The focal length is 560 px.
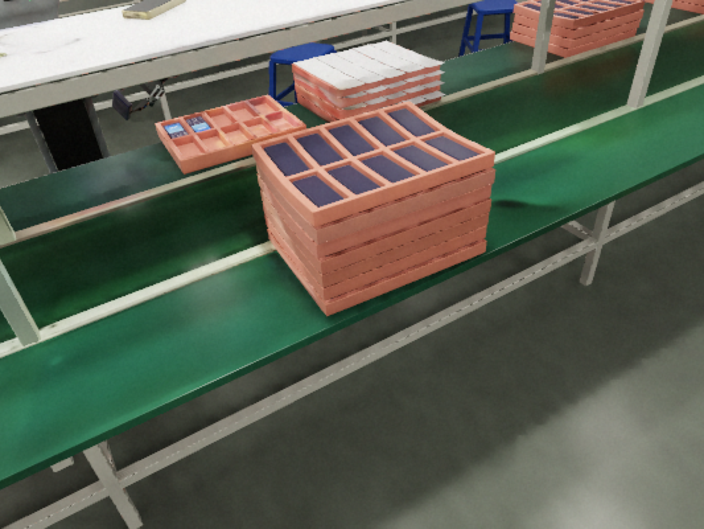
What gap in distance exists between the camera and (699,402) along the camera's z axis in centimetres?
180.0

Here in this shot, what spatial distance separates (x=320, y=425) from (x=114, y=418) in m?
0.935

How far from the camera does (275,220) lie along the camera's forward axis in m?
1.212

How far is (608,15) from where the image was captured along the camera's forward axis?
7.094ft

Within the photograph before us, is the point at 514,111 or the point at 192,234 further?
the point at 514,111

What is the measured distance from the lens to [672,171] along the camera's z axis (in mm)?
1511

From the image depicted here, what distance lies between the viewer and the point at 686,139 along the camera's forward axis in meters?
1.620

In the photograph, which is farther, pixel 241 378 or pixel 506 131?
pixel 241 378

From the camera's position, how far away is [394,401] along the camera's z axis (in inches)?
73.09

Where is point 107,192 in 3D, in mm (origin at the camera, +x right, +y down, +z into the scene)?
(-680, -200, 1548)

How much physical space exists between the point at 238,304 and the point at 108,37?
0.572 metres

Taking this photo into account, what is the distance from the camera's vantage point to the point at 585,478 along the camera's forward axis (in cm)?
161.8

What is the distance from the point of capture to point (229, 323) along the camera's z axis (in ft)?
3.666

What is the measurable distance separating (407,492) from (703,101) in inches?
60.31

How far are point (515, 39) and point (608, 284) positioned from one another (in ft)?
3.538

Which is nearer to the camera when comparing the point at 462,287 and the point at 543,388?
the point at 543,388

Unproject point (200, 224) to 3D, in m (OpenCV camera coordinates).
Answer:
(-0.384, -0.102, 1.410)
